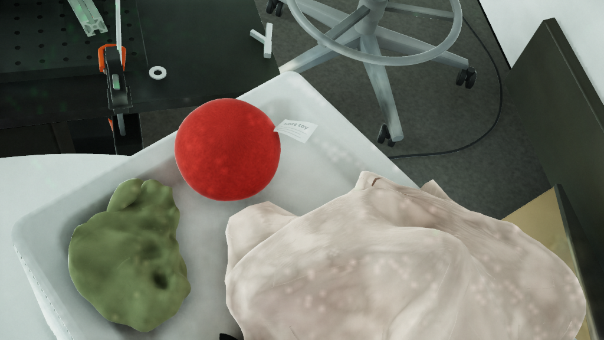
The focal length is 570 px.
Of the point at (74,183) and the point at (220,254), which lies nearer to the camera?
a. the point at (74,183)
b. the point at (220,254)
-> b
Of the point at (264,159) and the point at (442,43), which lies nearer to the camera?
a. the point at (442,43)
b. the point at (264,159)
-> b
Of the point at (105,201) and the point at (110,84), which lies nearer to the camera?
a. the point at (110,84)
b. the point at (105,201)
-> b
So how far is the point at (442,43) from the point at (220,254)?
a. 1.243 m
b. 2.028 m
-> a
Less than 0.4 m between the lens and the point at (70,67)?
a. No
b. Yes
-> a
